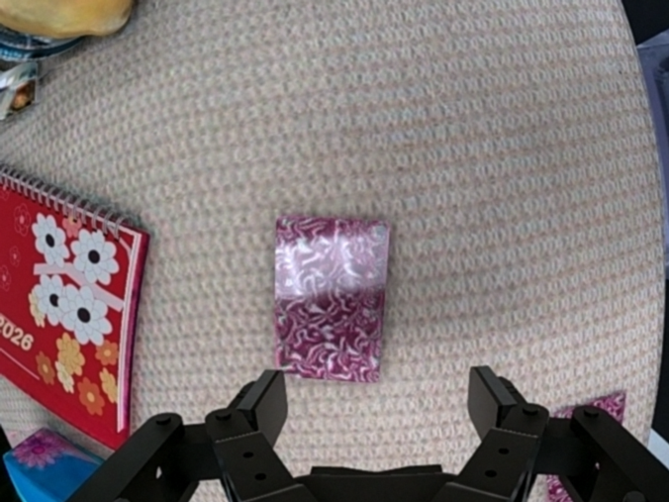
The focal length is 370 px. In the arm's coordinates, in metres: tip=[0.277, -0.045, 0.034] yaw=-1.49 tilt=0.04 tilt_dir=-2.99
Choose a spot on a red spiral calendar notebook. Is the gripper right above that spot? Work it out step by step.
Red spiral calendar notebook: at (87, 371)
Going straight down, the gripper lands at: (376, 346)
Offset right in the picture ≈ -0.191 m
Offset up in the picture ≈ -0.020 m
Picture right, in the arm's axes = (cos(yaw), sin(yaw)) = (cos(-1.49), sin(-1.49)) = (0.081, -0.997)
Picture up, in the arm's axes = (-sin(yaw), cos(yaw)) = (0.997, 0.081)
Move = offset right × picture right + offset up × picture up = -0.191 × (0.081, -0.997) + (-0.020) × (0.997, 0.081) = (-0.035, 0.189) m
Target = tip + move = (0.277, -0.045) + (-0.035, 0.189) = (0.242, 0.144) m
Length of the move = √((-0.035)² + 0.189²) = 0.192 m
Lined up (within 0.02 m)? 0.192 ≥ 0.02, so no
